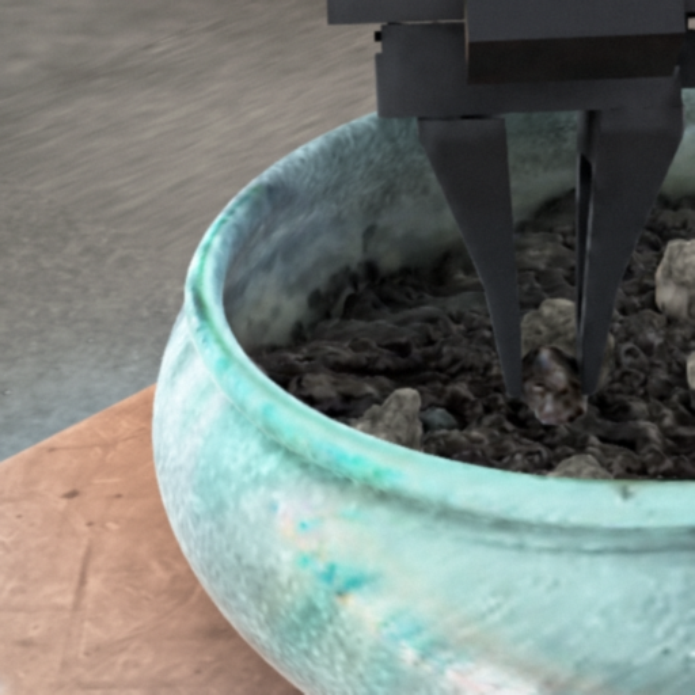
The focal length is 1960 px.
How big is the depth gap between the point at x=394, y=107 and the point at x=630, y=10?
Answer:
about 7.5 centimetres
camera to the small clod at x=553, y=401 distance pls
Answer:
about 48.4 centimetres
Checking: how far is the point at x=483, y=353 from my camera right now?
Answer:
about 55.2 centimetres
Let me know the depth of the point at x=501, y=120.
Answer:
about 45.1 centimetres
At what distance from the camera does the point at x=444, y=593 appear?
Answer:
about 41.5 centimetres
Quick one: depth of the point at x=589, y=380?
Answer:
about 49.1 centimetres
